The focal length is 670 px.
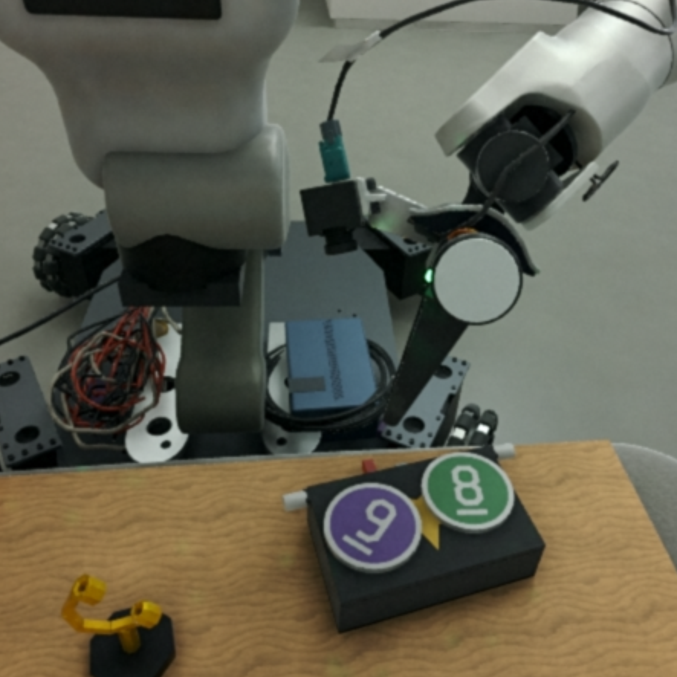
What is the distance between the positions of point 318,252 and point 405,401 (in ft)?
2.61

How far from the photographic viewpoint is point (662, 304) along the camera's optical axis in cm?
128.6

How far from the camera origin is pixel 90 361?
86.3 cm

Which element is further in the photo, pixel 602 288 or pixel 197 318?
pixel 602 288

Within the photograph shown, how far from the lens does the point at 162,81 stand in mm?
511

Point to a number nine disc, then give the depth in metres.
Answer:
(372,517), 0.437 metres

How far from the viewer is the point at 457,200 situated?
1574 millimetres

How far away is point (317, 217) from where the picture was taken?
0.36 metres

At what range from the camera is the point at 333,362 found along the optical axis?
33.36 inches

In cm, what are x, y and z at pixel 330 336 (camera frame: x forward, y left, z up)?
(88.4, 0.9, 0.4)

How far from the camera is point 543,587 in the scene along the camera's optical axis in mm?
448

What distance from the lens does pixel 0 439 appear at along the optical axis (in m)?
0.80

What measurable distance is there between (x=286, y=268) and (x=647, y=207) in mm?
990

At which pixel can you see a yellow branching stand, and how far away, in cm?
(116,654), 40.4 cm

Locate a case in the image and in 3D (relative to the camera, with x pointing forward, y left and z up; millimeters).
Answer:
(367, 595), at (403, -18, -149)

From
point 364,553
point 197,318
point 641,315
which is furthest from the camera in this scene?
point 641,315

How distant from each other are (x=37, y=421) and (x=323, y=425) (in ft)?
1.13

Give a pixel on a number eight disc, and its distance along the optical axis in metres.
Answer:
(450, 489), 0.454 metres

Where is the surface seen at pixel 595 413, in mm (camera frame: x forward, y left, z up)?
(1064, -414, -119)

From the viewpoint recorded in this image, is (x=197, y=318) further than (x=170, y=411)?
No

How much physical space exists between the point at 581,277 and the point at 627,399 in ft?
1.14
